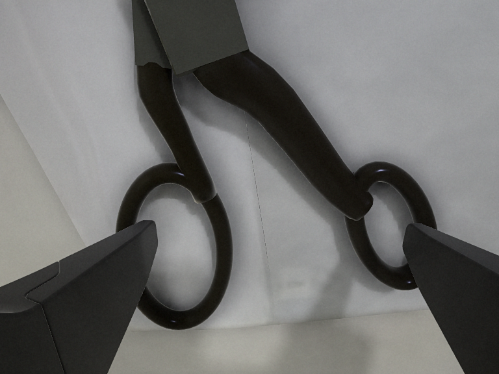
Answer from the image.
What horizontal-and-vertical displacement aligns the gripper with the black large scissors at (219,60)?
A: 0.8 in left; 2.2 in down
B: 0.8 in left; 2.2 in up
B: 0.8 in left; 2.2 in up

Would you say the surface at (242,234) is less than 0.5 in from the gripper's fingertips?
A: No
B: Yes
A: No

How far apart are the fingertips and the surface at (302,70)?
A: 3.7 in
B: 0.9 in
C: 2.3 in
D: 1.4 in
C: 2.3 in

in gripper-cam coordinates, is the surface at (323,141) an up move or a down move?
A: up
B: down
A: up

How far is the surface at (323,141) in front of your fingers, counting only the gripper's forward direction?
0.5 in.

distance left right from fingers to the surface at (323,141)?
0.6 in right.

What's the distance to the black large scissors at (219,60) from the camera position?
A: 3.7 in
B: 1.9 in
A: 3.7 in

